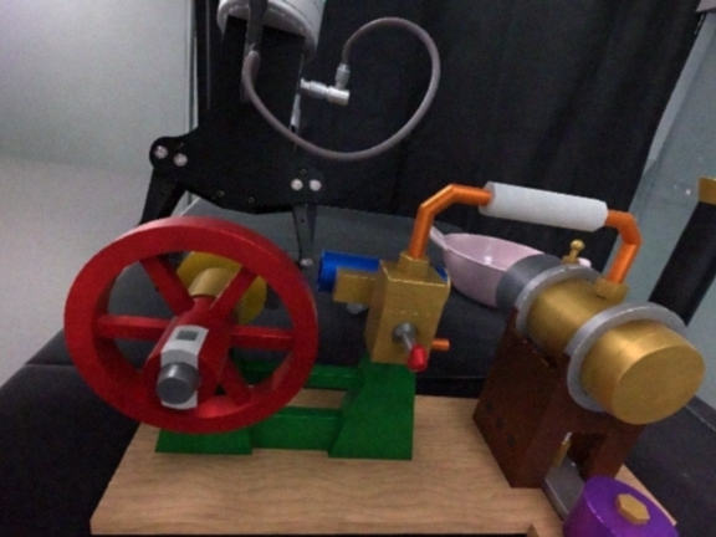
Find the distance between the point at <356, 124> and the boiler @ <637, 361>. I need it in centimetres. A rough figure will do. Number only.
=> 75
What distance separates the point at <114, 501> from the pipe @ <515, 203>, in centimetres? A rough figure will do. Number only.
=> 23
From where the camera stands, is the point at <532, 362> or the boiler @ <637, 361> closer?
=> boiler @ <637, 361>
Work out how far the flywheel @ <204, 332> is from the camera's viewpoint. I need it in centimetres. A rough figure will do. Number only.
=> 14
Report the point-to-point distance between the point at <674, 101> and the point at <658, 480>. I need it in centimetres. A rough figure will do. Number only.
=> 75
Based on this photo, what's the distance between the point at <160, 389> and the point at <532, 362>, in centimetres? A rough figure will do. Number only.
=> 19
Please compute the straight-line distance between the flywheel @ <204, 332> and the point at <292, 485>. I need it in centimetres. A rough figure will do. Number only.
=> 11
